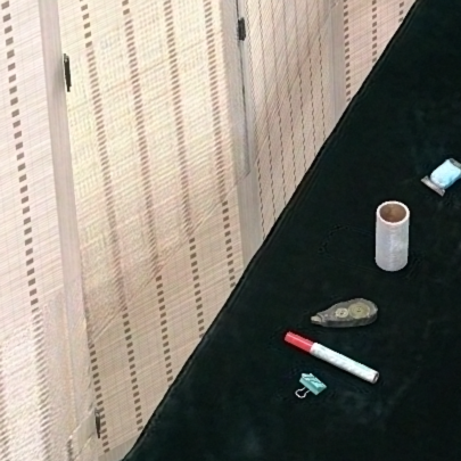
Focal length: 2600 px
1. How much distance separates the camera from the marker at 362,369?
Looks like 3.57 m.
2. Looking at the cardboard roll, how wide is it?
0.05 m wide.
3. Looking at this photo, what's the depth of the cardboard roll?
It's roughly 3.68 m from the lens.
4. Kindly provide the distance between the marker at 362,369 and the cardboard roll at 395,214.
Somewhere around 0.25 m.
